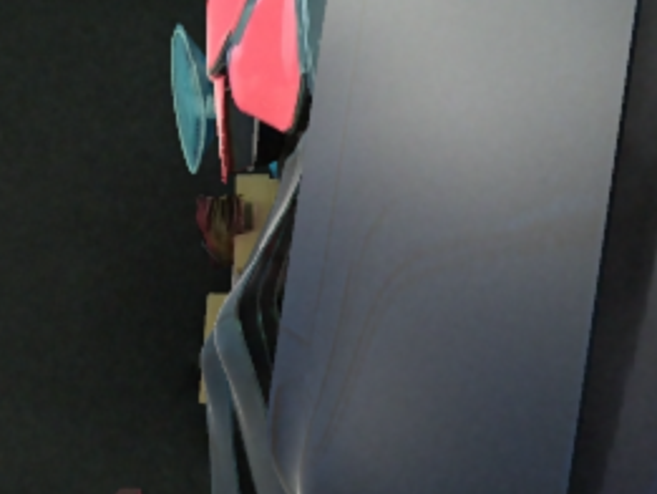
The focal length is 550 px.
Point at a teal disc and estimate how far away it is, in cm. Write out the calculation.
Location: (192, 89)
Opposite edges: (182, 28), (203, 157)
Apparent size = √((203 − 182)² + (157 − 28)²) = 131 px
Physical size ≈ 28.2 cm
Depth = focal length × physical size ÷ apparent size = 550 × 28.2 ÷ 131 = 118.4 cm
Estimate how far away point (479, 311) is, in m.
0.097
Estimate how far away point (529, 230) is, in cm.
9.0
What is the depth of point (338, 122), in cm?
12.7
